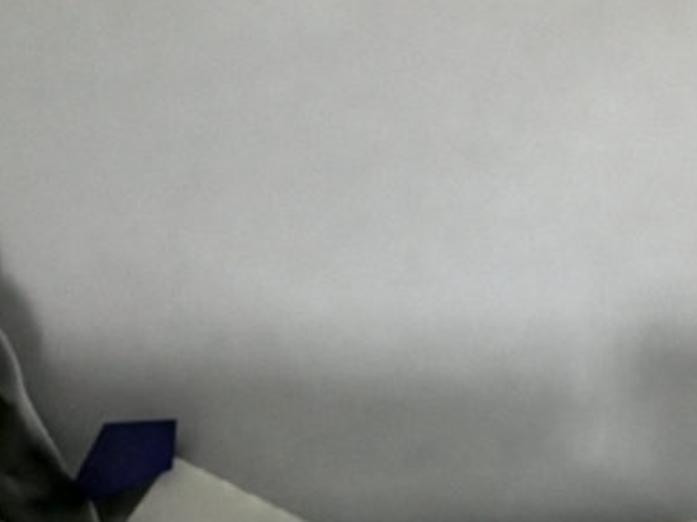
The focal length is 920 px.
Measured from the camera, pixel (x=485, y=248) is 151mm away.
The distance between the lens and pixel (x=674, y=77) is 150mm.
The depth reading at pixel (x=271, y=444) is 151mm.
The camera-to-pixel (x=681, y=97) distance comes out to 150mm.
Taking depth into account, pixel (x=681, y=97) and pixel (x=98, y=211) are 98mm apart.
